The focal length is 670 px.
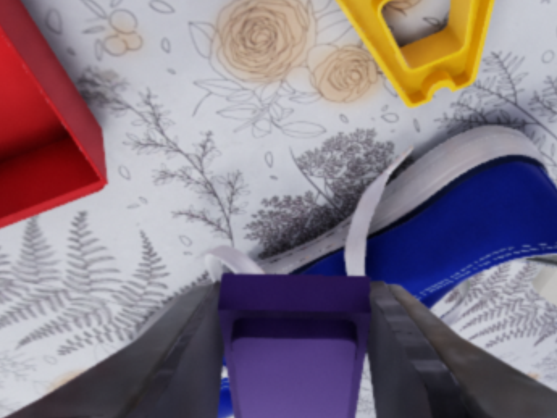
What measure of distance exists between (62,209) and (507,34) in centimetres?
20.4

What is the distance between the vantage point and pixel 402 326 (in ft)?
0.368

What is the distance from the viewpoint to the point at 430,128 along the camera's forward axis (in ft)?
1.014

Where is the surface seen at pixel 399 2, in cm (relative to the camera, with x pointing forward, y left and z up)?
(26.0, -4.7, 7.9)

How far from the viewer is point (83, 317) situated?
34.2 centimetres

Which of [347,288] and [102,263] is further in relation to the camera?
[102,263]

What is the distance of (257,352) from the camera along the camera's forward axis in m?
0.139

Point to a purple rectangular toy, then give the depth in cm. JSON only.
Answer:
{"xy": [314, 404], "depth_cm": 15.6}

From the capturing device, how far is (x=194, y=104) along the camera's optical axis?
0.884 feet

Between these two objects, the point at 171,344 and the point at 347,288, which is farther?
the point at 347,288

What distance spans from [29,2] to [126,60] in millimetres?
38

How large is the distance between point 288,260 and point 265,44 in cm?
11.5

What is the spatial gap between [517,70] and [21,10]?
0.204m

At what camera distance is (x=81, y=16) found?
23.4 cm

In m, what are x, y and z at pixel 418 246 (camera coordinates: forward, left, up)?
(0.294, -0.062, -0.017)

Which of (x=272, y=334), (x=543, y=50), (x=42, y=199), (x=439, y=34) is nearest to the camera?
(x=272, y=334)

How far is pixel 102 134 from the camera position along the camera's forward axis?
0.263 meters

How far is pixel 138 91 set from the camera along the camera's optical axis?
0.851ft

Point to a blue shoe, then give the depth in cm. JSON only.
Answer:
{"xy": [467, 221], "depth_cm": 28.9}
